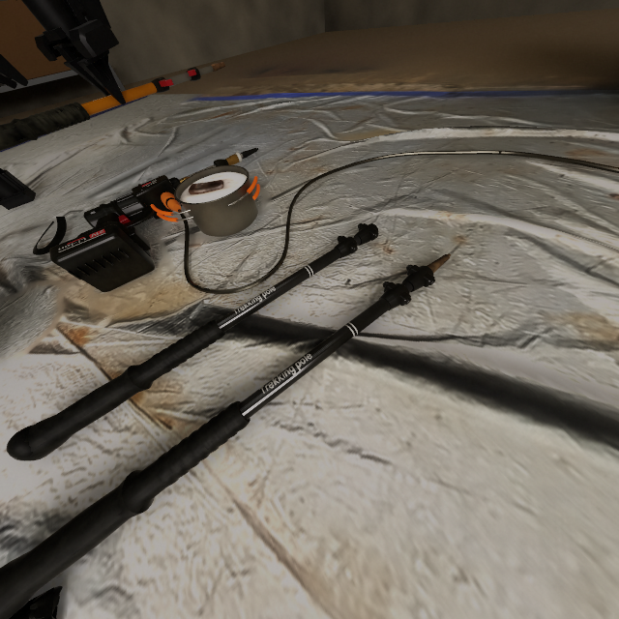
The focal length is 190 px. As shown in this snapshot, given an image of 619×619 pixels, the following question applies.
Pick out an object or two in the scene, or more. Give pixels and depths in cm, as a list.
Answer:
- hose [595,165]: 32.8 cm
- black trekking pole [127,383]: 19.2 cm
- cordless pressure washer gun [125,254]: 27.6 cm
- orange trekking pole [14,137]: 34.4 cm
- metal pot [236,191]: 29.9 cm

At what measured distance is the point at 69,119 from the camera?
0.385 m

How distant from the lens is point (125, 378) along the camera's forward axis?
0.633ft

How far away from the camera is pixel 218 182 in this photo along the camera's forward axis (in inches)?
12.99

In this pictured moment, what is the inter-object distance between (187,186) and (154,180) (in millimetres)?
112

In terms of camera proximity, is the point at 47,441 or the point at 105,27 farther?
the point at 105,27

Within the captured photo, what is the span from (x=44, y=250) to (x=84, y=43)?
1.215ft

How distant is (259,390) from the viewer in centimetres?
18.1

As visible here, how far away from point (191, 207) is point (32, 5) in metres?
0.438

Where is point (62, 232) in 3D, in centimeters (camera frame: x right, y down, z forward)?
(-52.5, -16.3, 41.0)

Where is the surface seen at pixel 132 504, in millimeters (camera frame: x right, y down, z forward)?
(-130, 144, 142)

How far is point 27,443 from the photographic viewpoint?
0.170m

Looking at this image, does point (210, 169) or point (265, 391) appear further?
point (210, 169)

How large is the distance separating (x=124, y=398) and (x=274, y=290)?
7.48 inches

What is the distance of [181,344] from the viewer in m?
0.210

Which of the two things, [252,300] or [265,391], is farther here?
[252,300]

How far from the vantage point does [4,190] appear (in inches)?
19.78

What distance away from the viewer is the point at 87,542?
135mm
